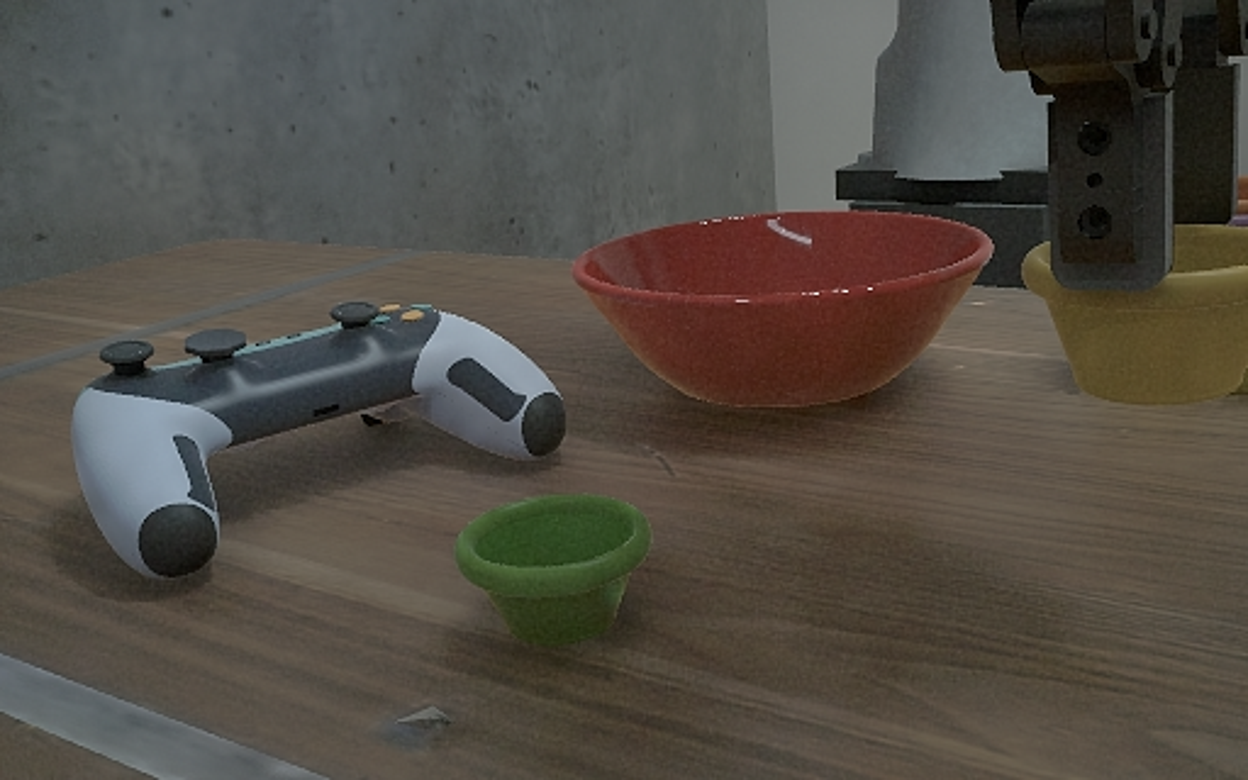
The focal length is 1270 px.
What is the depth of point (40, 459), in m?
0.50
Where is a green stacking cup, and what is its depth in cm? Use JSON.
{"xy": [583, 576], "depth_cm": 30.2}
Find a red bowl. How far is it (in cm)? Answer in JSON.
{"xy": [827, 298], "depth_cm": 42.2}
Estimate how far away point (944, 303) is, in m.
0.45
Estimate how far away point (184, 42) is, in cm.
95.7
